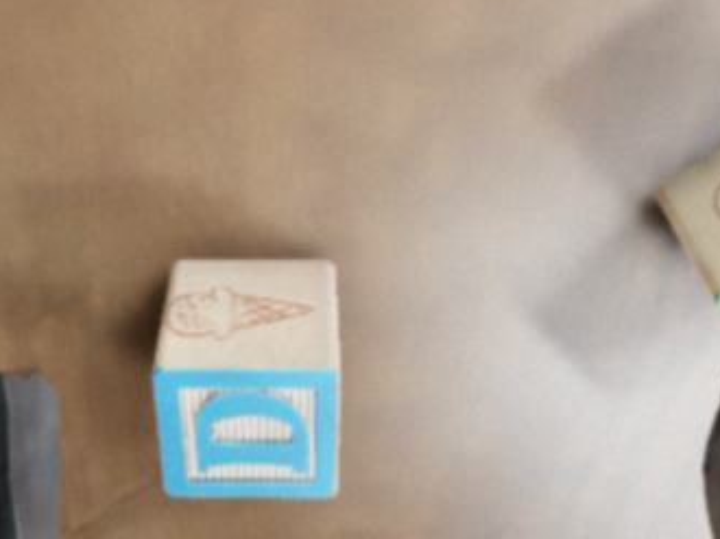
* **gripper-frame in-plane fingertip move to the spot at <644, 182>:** Right 6 cm and down 2 cm
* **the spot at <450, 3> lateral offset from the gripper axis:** Right 2 cm
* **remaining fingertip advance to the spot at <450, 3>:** 8 cm
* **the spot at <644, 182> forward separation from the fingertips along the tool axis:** 8 cm
